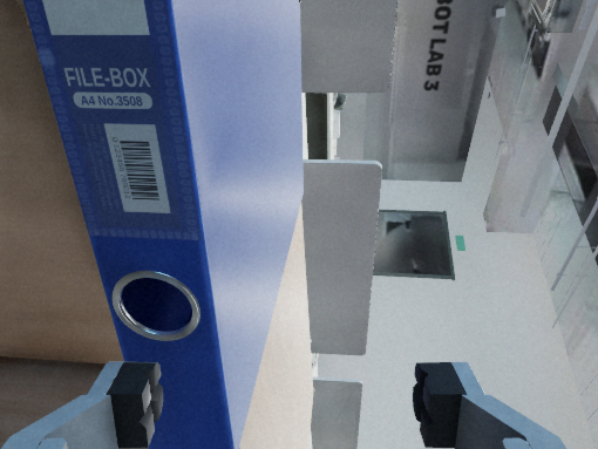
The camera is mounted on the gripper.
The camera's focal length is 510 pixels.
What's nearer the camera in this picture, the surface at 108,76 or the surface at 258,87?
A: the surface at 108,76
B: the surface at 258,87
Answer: A
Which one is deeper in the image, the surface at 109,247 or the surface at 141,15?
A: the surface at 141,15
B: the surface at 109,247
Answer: B
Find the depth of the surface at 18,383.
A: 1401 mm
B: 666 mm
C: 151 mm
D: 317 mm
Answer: D
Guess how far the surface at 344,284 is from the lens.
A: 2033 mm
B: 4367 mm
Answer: A
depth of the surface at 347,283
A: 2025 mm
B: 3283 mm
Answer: A
